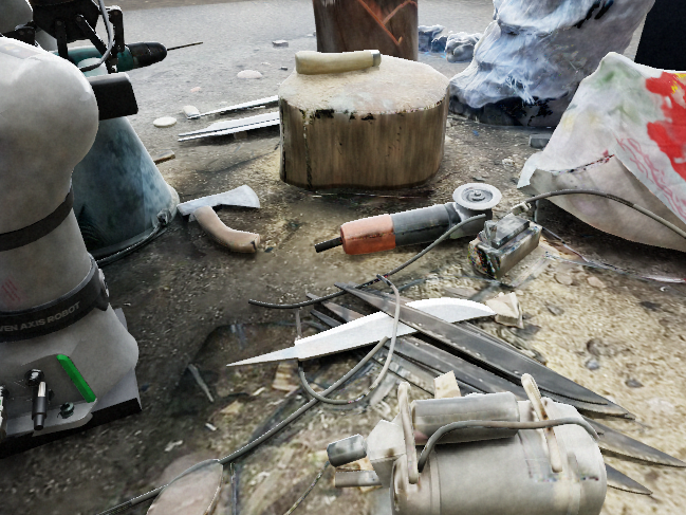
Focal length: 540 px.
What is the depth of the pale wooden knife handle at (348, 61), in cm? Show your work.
True size ~ 17.0 cm
Opposite edges: (295, 63), (381, 61)
Size in pixels = sqrt((381 - 295)**2 + (63 - 61)**2) = 86 px
Depth = focal length * true size / size in pixels = 540 * 17.0 / 86 = 106.7 cm
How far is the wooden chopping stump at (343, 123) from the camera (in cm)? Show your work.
True size ~ 30.6 cm
Opposite edges: (280, 123), (446, 123)
Size in pixels = 446 - 280 = 166 px
Depth = focal length * true size / size in pixels = 540 * 30.6 / 166 = 99.5 cm
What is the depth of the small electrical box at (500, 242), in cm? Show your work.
True size ~ 11.6 cm
Opposite edges: (473, 265), (528, 220)
Size in pixels = sqrt((528 - 473)**2 + (265 - 220)**2) = 71 px
Depth = focal length * true size / size in pixels = 540 * 11.6 / 71 = 88.2 cm
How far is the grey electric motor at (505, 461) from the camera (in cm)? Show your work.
True size ~ 19.3 cm
Opposite edges: (373, 466), (603, 459)
Size in pixels = sqrt((603 - 373)**2 + (466 - 459)**2) = 230 px
Depth = focal length * true size / size in pixels = 540 * 19.3 / 230 = 45.3 cm
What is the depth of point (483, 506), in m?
0.441
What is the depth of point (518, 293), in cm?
80.7
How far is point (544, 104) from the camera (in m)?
1.232
